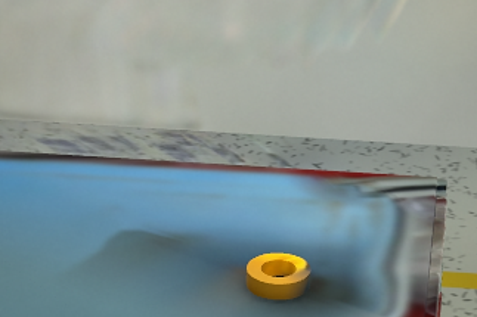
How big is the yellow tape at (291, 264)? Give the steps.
Real size ~ 7.0 cm
Edges: (246, 276), (309, 276)
Apparent size = 309 - 246 = 63 px
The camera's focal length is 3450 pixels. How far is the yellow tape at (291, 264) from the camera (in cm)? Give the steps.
Depth = focal length * real size / apparent size = 3450 * 7.0 / 63 = 383.3 cm
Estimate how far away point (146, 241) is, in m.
3.953
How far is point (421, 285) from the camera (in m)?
3.882
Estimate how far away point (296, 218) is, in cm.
401.3
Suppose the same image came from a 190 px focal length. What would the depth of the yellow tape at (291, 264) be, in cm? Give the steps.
Depth = focal length * real size / apparent size = 190 * 7.0 / 63 = 21.1 cm
